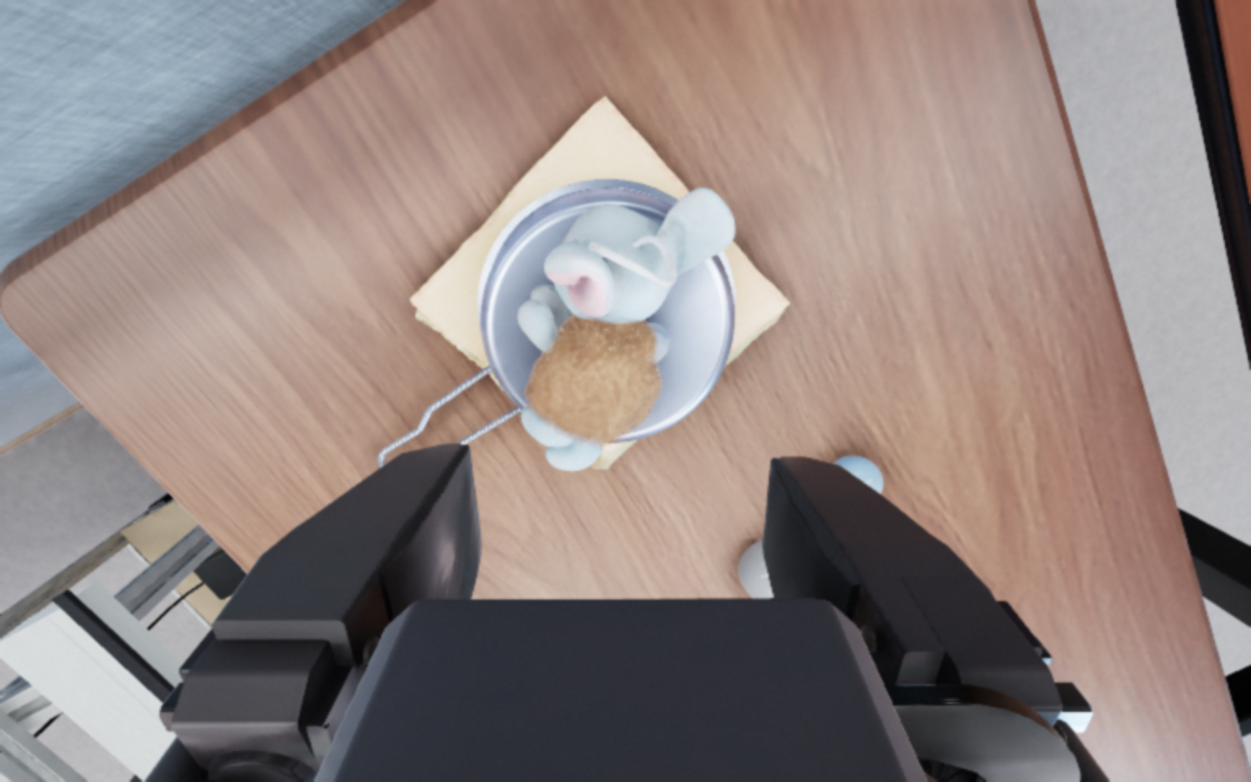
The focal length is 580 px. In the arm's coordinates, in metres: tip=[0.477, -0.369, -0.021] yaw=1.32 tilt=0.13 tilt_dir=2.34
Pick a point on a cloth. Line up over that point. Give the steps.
Cloth: at (456, 308)
Spot straight below the gripper: (609, 384)
Error right in the picture ≈ -0.056 m
Error up in the picture ≈ 0.010 m
Picture right, in the arm's axes = (cos(yaw), sin(yaw)) = (cos(1.32), sin(1.32)) = (0.248, 0.969)
Picture up, in the arm's axes = (-sin(yaw), cos(yaw)) = (-0.969, 0.248)
Move = error right × picture right + error up × picture up = -0.056 × (0.248, 0.969) + 0.010 × (-0.969, 0.248) = (-0.024, -0.052) m
Goal = tip + move = (0.477, -0.369) + (-0.024, -0.052) = (0.453, -0.421) m
Length of the move = √((-0.024)² + (-0.052)²) = 0.057 m
Already lined up (within 0.02 m)? 0.057 ≥ 0.02, so no
